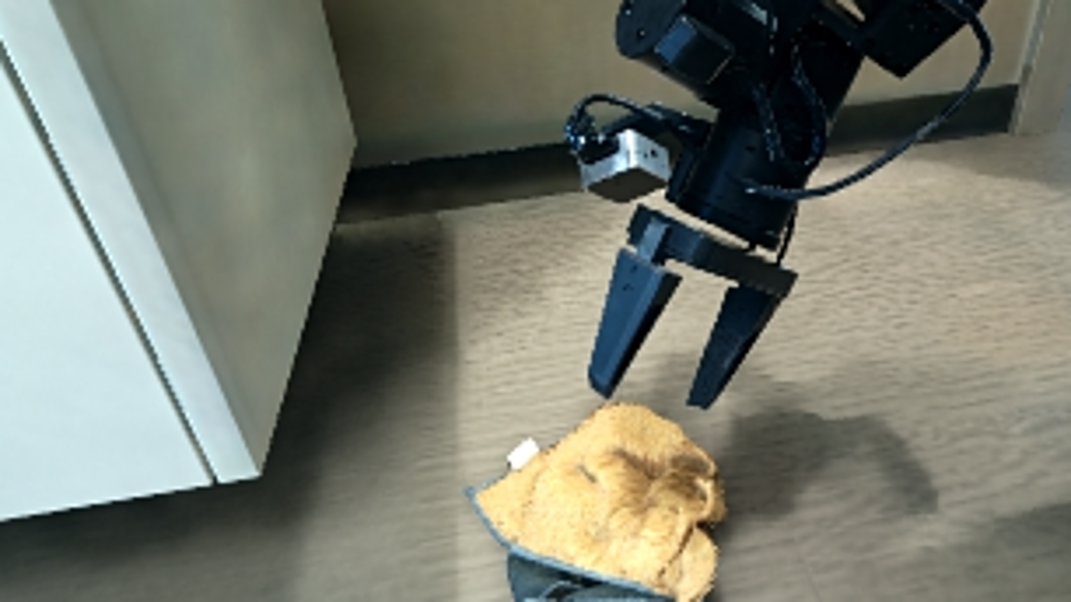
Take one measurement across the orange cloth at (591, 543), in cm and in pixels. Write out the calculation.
Real size ≈ 12.8 cm
Edges: (511, 582), (720, 482)
Apparent size = sqrt((720 - 511)^2 + (582 - 482)^2) = 232 px
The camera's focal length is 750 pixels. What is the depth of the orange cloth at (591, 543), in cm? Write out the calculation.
Distance from the camera = focal length * real size / apparent size = 750 * 12.8 / 232 = 41.4 cm
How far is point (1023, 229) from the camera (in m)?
0.674
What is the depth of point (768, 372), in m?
0.532
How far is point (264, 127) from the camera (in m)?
0.401
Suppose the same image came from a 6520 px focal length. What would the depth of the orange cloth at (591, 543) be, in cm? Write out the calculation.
Distance from the camera = focal length * real size / apparent size = 6520 * 12.8 / 232 = 359.7 cm
